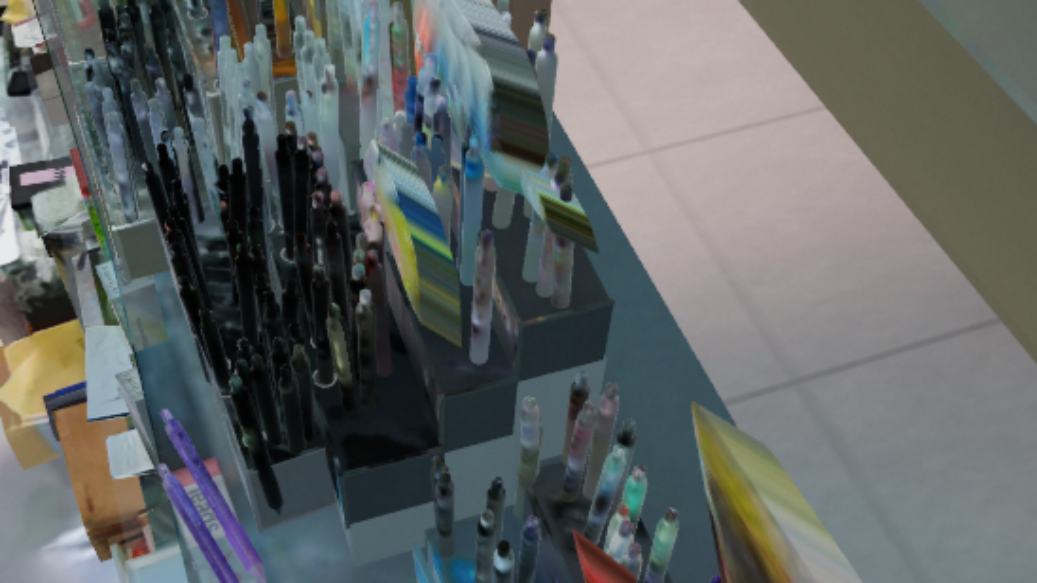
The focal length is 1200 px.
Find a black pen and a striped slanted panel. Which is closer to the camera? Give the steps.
Black pen: at (277, 453), depth ≈ 70.2 cm
Striped slanted panel: at (415, 237), depth ≈ 59.7 cm
Depths: 59.7 < 70.2
Closer to the camera: striped slanted panel
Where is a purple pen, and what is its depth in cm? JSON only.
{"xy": [248, 561], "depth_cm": 71.2}
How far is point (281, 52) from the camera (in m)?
0.789
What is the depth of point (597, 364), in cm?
65.8
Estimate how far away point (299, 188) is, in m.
0.680
